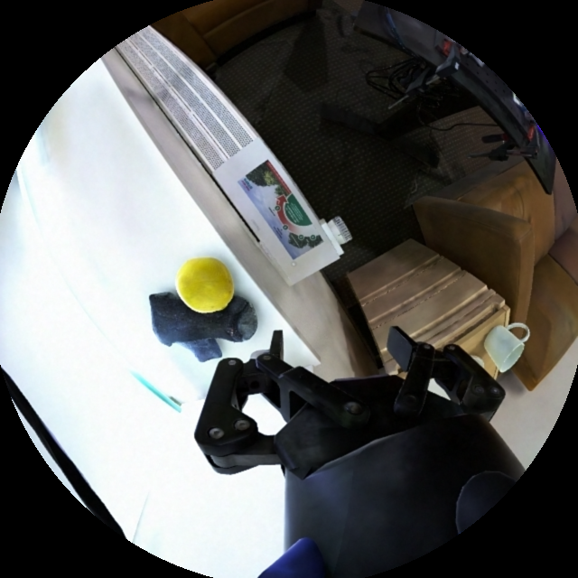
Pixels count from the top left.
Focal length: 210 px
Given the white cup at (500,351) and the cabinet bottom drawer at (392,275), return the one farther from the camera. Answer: The cabinet bottom drawer
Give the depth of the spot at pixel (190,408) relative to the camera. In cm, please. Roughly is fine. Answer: 43 cm
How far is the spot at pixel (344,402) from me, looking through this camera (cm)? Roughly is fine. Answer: 7 cm
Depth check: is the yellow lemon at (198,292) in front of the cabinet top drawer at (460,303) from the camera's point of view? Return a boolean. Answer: True
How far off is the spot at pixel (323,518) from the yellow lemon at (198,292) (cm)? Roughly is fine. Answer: 23 cm
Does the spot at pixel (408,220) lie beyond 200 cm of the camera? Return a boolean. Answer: False
